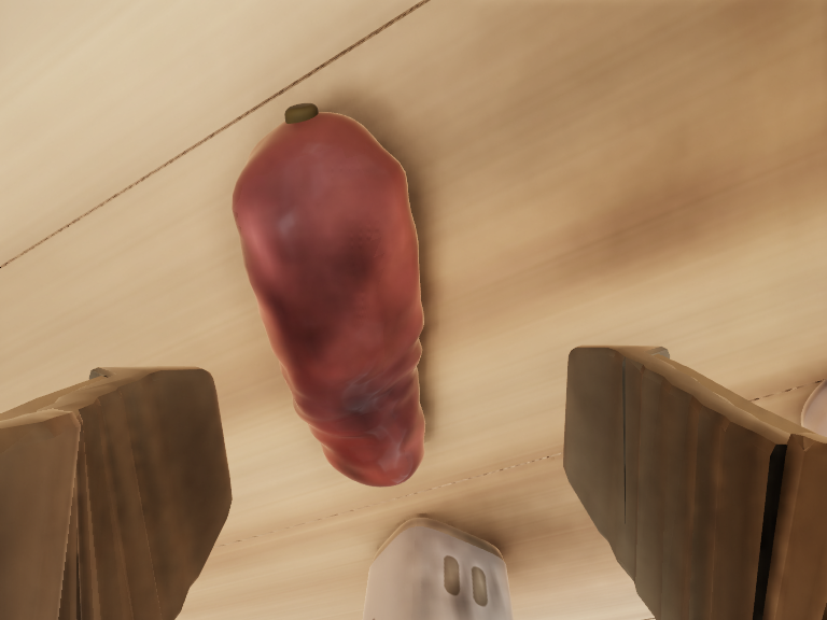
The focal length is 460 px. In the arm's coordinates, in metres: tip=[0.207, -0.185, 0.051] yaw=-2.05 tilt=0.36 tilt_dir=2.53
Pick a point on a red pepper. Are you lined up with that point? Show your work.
Red pepper: at (336, 220)
Going straight down, the gripper lands at: (402, 304)
Error right in the picture ≈ -0.012 m
Error up in the picture ≈ 0.026 m
Picture right, in the arm's axes = (cos(yaw), sin(yaw)) = (cos(-2.05), sin(-2.05)) = (-0.461, -0.887)
Picture up, in the arm's axes = (-sin(yaw), cos(yaw)) = (0.887, -0.461)
Move = error right × picture right + error up × picture up = -0.012 × (-0.461, -0.887) + 0.026 × (0.887, -0.461) = (0.029, -0.001) m
New position = tip + move = (0.207, -0.185) + (0.029, -0.001) = (0.236, -0.186) m
Length of the move = √(0.029² + (-0.001)²) = 0.029 m
Lined up (within 0.02 m)? 0.029 ≥ 0.02, so no
